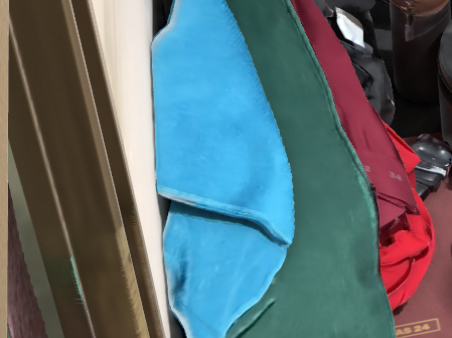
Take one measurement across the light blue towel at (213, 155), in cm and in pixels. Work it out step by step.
Real size ≈ 11.2 cm
Endpoints: (156, 159), (285, 151)
Size in the image = √((285 - 156)² + (159 - 151)²) = 129 px
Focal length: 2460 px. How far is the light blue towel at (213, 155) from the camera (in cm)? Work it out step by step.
Depth = focal length · real size / size in the image = 2460 · 11.2 / 129 = 213.6 cm
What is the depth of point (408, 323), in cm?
207.0
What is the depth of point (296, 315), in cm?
198.5
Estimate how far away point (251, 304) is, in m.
1.98
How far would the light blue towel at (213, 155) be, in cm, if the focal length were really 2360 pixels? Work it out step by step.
Depth = focal length · real size / size in the image = 2360 · 11.2 / 129 = 204.9 cm
